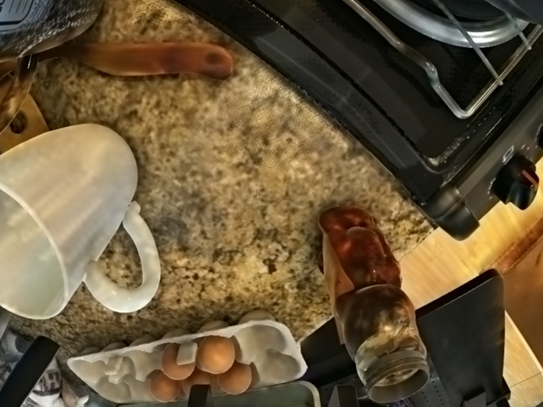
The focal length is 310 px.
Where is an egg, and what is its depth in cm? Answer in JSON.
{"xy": [218, 360], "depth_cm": 27.3}
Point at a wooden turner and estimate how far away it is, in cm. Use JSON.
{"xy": [165, 62], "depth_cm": 17.7}
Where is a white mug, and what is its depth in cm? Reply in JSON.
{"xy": [74, 185], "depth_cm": 13.6}
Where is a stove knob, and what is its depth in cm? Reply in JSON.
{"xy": [511, 190], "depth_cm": 21.2}
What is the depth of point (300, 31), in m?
0.164
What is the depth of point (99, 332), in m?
0.331
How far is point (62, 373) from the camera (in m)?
0.394
